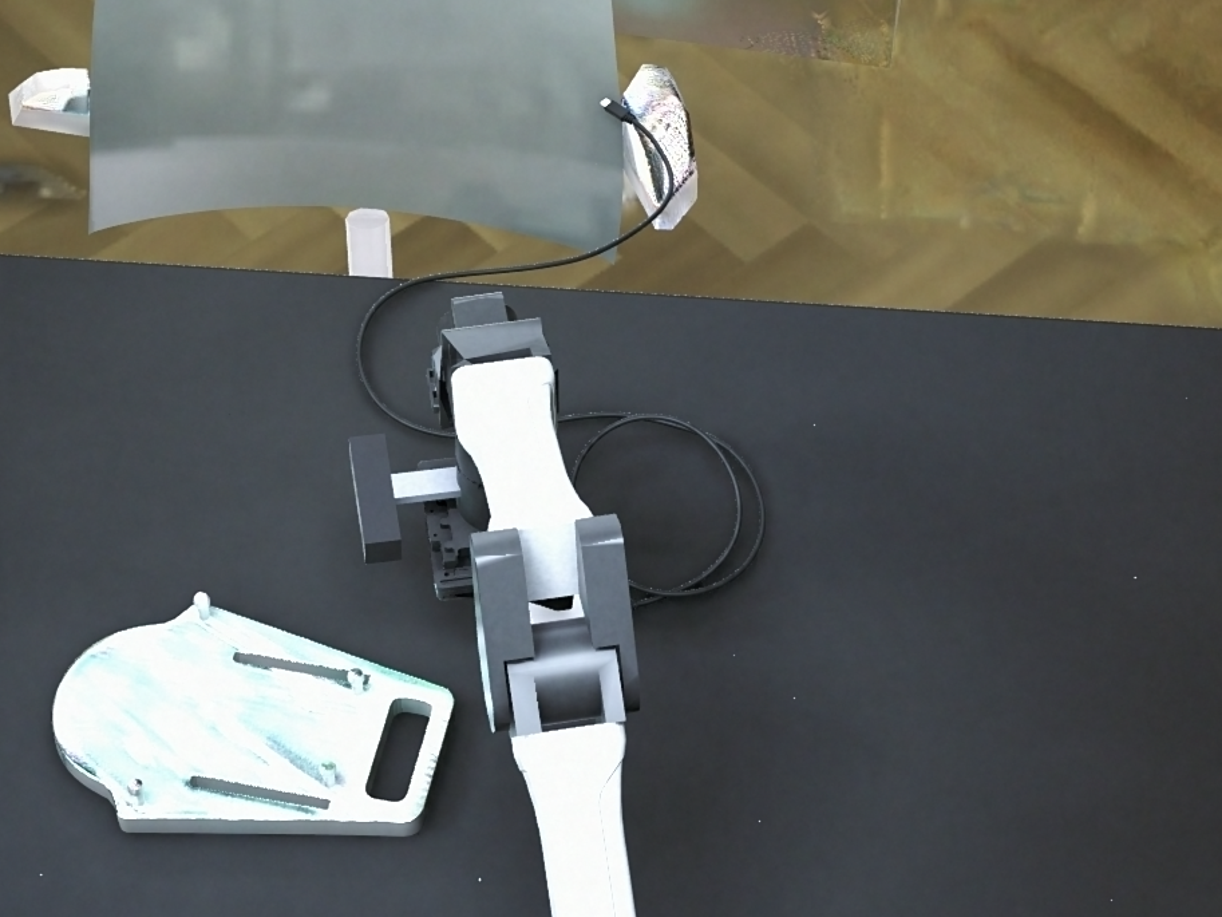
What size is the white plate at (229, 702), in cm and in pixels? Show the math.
True size ≈ 28.7 cm
Edge pixels: (52, 711), (455, 717)
Size in the image = √((455 − 52)² + (717 − 711)²) = 403 px
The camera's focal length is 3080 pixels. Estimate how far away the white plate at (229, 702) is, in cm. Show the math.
Distance = focal length × true size ÷ size in the image = 3080 × 28.7 ÷ 403 = 219.3 cm
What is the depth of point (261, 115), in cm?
274.4
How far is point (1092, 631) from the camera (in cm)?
228.5
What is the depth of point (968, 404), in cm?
242.0
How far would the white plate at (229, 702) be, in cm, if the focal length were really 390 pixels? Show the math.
Distance = focal length × true size ÷ size in the image = 390 × 28.7 ÷ 403 = 27.8 cm
